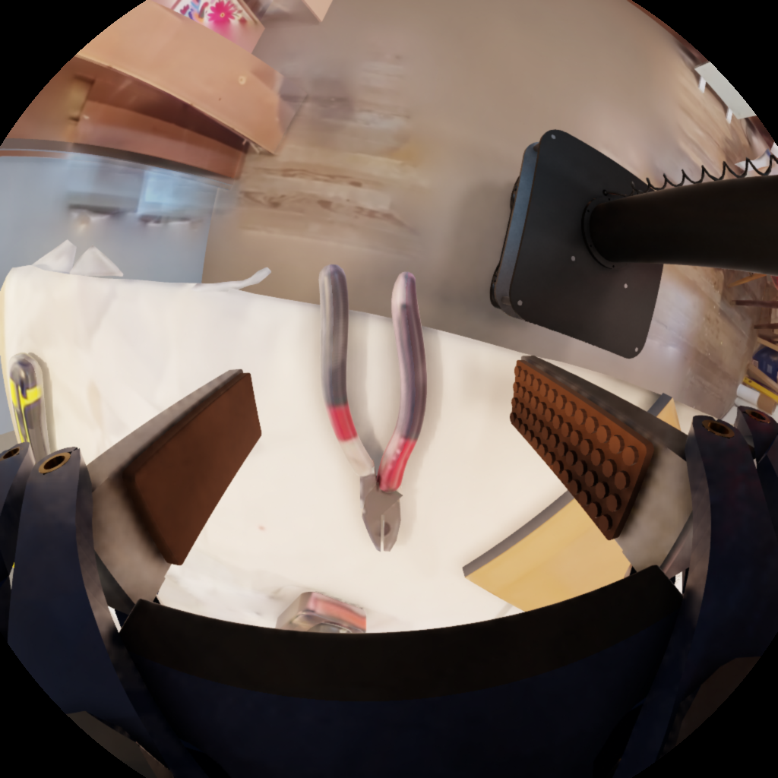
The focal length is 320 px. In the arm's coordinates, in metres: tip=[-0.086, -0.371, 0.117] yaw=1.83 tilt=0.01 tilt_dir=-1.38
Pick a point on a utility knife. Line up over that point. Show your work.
Utility knife: at (33, 423)
Where the gripper would land: (380, 343)
Error right in the image ≈ -0.314 m
Error up in the image ≈ -0.036 m
Image right, in the arm's axes = (cos(yaw), sin(yaw)) = (cos(1.83), sin(1.83)) = (-0.256, 0.967)
Image up, in the arm's axes = (-sin(yaw), cos(yaw)) = (-0.967, -0.256)
Move = error right × image right + error up × image up = -0.314 × (-0.256, 0.967) + (-0.036) × (-0.967, -0.256) = (0.115, -0.294) m
Target = tip + move = (-0.086, -0.371) + (0.115, -0.294) = (0.029, -0.665) m
Length of the move = √(0.115² + (-0.294)²) = 0.316 m
Lined up before the move (within 0.02 m)? 0.316 ≥ 0.02, so no
